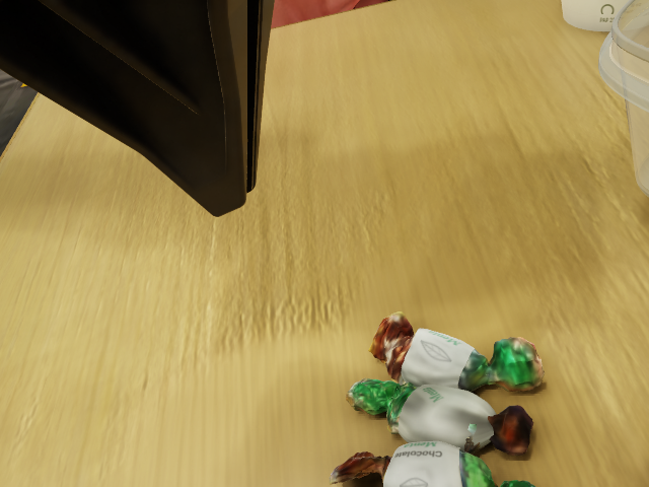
> Tell me the distance from the viewpoint to point (284, 398).
[A] 430 mm
[B] 226 mm
B
> In this picture, how far from the camera is point (309, 326)?
[A] 250 mm
[B] 134 mm
A
> How far off is point (342, 415) from whoever took this picture?
[A] 216 mm
[B] 457 mm
[C] 48 mm
[D] 102 mm
A
> Distance of point (342, 415) relative to point (284, 398)?
22 mm.
> Is point (81, 428) more remote from the camera than point (124, 242)?
[A] Yes
[B] No
B
